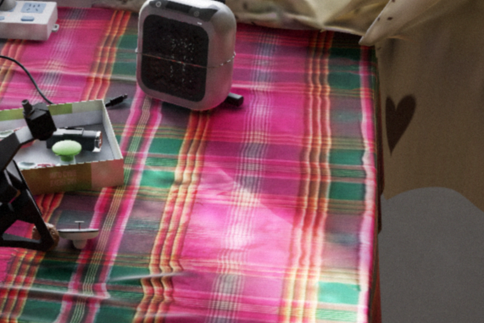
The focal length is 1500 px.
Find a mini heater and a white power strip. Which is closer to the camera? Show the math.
Mini heater: pixel (177, 23), depth ≈ 188.6 cm
White power strip: pixel (42, 18), depth ≈ 213.4 cm
Compare the depths: 188.6 < 213.4
Answer: mini heater
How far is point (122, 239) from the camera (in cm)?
168.0
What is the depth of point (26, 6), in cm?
217.0
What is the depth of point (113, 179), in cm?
177.3
